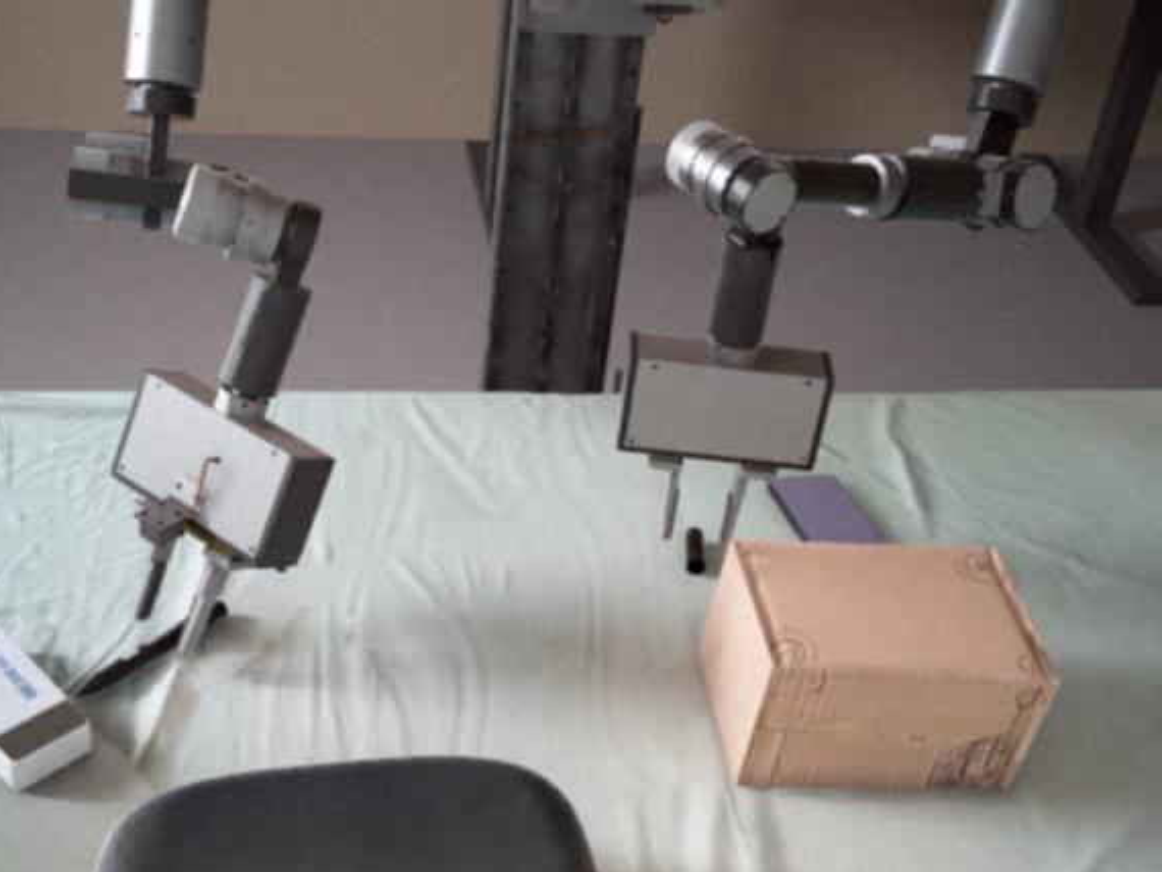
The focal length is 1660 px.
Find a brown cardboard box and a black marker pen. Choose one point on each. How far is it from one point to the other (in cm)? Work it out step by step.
Brown cardboard box: pixel (895, 657), depth ~ 112.3 cm
Black marker pen: pixel (147, 657), depth ~ 119.7 cm
Gap in the image plane ~ 52.1 cm
Depth gap = 119.7 - 112.3 = 7.4 cm
Distance = sqrt(gap in the image plane**2 + depth gap**2) = sqrt(52.1**2 + 7.4**2) = 52.6 cm
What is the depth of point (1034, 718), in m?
1.142
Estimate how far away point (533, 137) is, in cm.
182.6
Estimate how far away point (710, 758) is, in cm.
117.6
